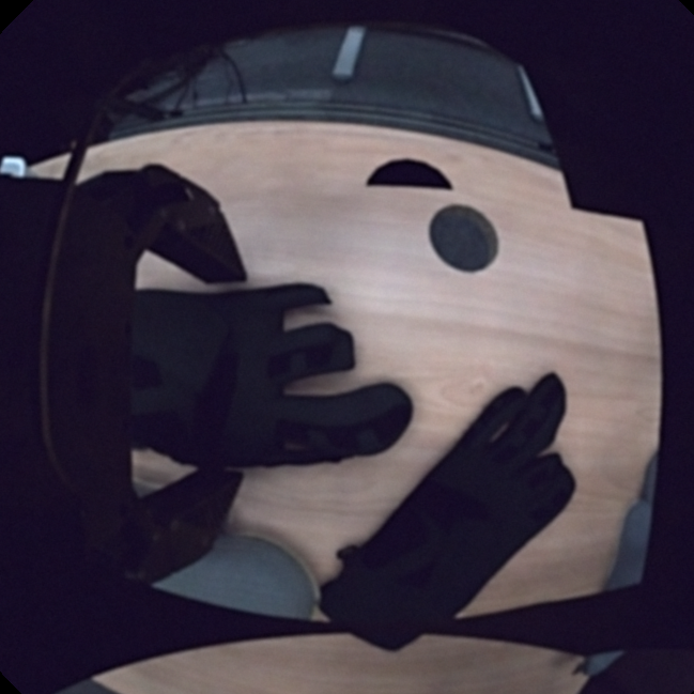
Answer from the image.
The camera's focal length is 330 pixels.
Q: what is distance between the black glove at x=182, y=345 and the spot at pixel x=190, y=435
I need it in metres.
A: 0.051 m
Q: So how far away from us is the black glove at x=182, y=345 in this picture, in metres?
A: 0.175 m
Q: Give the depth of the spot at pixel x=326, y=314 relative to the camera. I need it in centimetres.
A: 19.5 cm
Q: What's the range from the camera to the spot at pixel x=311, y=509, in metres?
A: 0.184 m
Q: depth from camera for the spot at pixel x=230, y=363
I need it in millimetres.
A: 175 mm
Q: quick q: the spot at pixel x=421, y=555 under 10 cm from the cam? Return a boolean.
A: false
